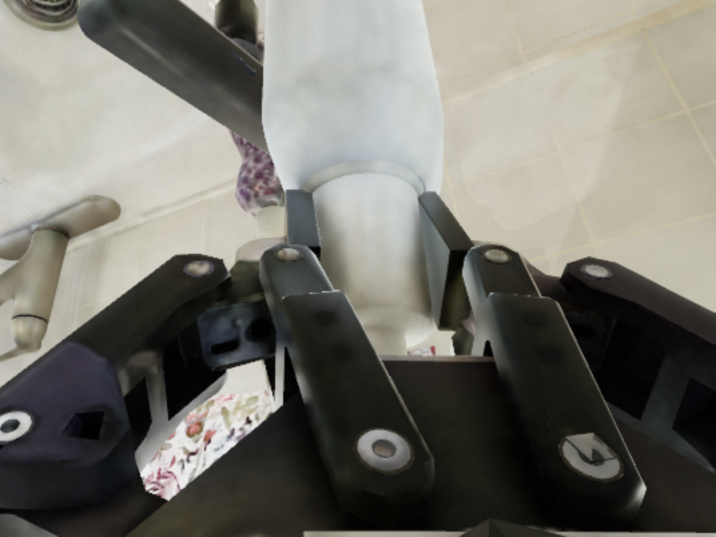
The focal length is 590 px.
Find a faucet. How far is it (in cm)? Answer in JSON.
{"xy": [36, 301], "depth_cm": 81.9}
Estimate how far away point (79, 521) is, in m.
0.074
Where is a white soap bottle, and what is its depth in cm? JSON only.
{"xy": [321, 94], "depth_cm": 14.6}
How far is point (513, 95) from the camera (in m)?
0.663
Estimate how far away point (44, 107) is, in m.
0.914
